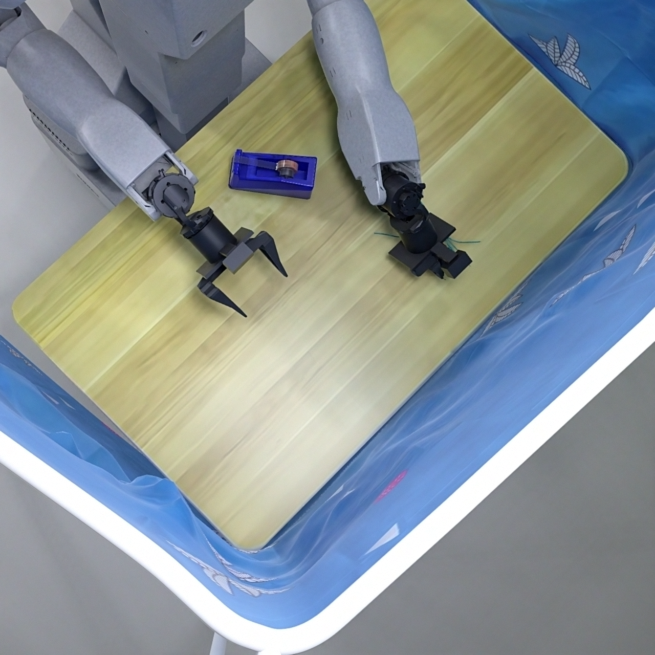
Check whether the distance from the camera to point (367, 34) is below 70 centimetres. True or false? false
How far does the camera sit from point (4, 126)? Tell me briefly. 241 centimetres or so.
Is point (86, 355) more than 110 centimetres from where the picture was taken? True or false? true
